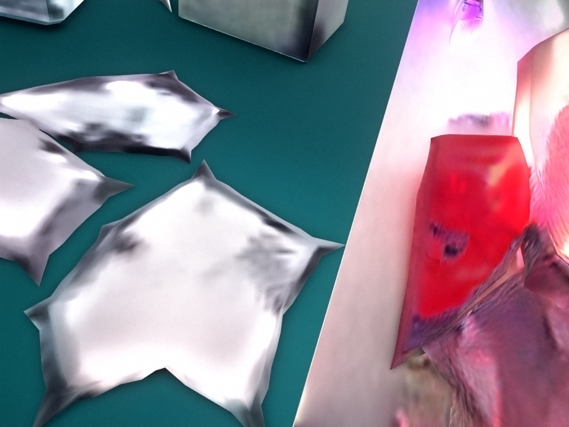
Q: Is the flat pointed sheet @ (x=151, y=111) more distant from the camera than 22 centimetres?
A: Yes.
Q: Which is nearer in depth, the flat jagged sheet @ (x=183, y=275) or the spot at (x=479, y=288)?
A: flat jagged sheet @ (x=183, y=275)
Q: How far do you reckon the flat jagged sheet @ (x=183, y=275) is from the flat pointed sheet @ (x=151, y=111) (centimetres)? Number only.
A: 18.6
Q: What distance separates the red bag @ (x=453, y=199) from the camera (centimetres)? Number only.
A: 135.6
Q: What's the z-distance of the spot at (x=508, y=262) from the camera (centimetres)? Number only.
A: 136.1
